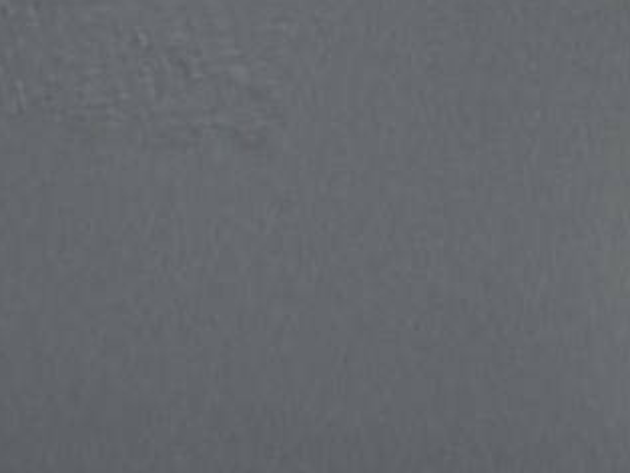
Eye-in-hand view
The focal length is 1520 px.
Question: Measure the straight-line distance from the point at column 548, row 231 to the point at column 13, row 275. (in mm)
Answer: About 179 millimeters, straight-line.

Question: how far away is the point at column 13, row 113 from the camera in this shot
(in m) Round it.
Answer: Roughly 0.50 meters from the viewpoint.

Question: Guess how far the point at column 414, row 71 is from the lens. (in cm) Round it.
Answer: Its depth is about 53 centimeters.

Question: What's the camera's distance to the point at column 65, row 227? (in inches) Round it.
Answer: The depth is 19 inches.

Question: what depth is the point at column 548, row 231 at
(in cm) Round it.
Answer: About 51 centimeters.

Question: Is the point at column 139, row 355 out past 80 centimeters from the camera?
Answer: no

